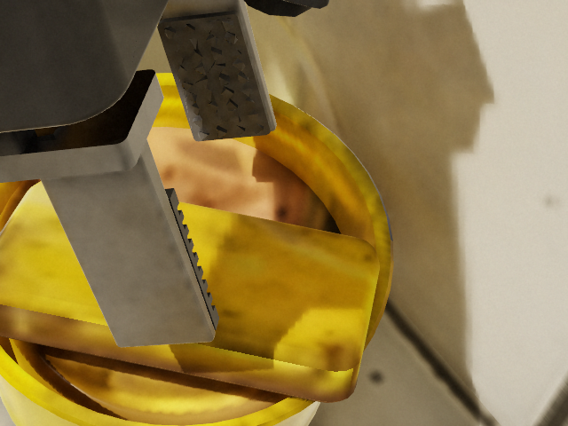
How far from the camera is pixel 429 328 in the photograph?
430 millimetres

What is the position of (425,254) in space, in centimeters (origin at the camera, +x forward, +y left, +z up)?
(41.4, -4.4, -1.3)

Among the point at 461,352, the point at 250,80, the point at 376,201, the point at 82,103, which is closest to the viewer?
the point at 82,103

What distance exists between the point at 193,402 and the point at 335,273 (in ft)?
0.173

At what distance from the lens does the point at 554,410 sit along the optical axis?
392 millimetres

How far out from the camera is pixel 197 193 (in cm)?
40.8

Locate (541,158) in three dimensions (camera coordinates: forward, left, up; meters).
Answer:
(0.348, -0.067, 0.014)

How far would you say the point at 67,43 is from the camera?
230 millimetres

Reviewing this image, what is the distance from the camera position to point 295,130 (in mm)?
400

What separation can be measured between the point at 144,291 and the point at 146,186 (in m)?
0.031

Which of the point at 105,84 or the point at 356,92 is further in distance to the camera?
the point at 356,92

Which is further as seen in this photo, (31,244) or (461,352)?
(461,352)

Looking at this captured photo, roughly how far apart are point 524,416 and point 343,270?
85 millimetres

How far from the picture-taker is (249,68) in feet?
1.175

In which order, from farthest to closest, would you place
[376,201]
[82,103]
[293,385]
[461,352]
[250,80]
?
[461,352] → [376,201] → [250,80] → [293,385] → [82,103]

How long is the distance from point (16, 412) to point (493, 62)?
16.6cm

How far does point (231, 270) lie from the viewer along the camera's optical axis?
357 mm

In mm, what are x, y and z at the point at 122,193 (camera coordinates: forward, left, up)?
(280, 34, 4)

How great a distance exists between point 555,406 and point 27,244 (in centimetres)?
15.9

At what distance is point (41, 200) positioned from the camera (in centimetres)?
37.3

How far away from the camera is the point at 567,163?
340mm

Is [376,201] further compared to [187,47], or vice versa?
[376,201]

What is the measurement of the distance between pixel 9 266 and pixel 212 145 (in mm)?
90
